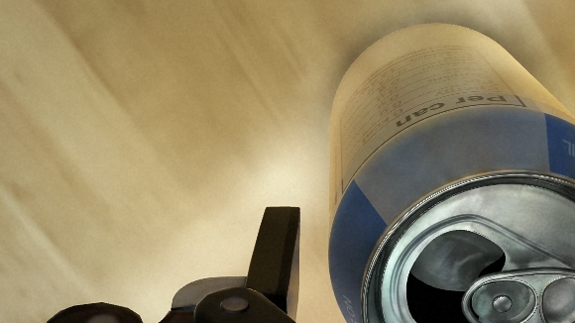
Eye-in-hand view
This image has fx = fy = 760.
the soda can at (x=494, y=243) vs the point at (x=103, y=181) nearer camera: the soda can at (x=494, y=243)
the point at (x=573, y=2) depth (from camera): 240 mm
the point at (x=168, y=249) depth (from camera): 279 mm
sensor-to-point at (x=326, y=26) distance: 247 mm
range the point at (x=17, y=166) to the soda can at (x=494, y=243): 188 mm
true distance the point at (x=427, y=301) to the point at (x=168, y=249): 111 mm
the point at (x=558, y=238) camera depth: 139 mm
